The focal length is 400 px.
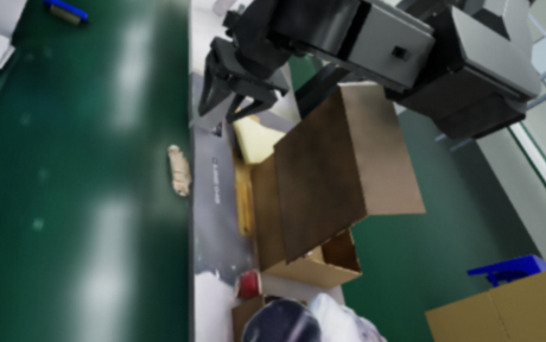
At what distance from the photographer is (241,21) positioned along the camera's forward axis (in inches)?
18.46

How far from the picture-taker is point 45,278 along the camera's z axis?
1.410 feet

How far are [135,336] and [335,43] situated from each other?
395 mm

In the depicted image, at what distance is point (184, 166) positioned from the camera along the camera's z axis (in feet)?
2.141

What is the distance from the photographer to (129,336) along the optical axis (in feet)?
1.519

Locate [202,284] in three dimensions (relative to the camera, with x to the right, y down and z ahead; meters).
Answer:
(-0.097, 0.154, 0.551)

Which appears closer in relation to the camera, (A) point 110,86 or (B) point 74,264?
(B) point 74,264

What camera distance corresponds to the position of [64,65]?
1.946 ft

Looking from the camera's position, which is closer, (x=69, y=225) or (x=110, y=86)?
(x=69, y=225)

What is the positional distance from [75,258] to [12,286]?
7.1 centimetres

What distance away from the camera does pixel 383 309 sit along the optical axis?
2.180 m

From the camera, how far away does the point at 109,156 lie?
22.36 inches

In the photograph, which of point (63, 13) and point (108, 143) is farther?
point (63, 13)

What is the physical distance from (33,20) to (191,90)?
0.282 meters

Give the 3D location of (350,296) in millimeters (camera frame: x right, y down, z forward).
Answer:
(377, 613, 2041)

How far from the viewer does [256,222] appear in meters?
0.684

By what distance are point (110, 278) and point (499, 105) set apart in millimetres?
509
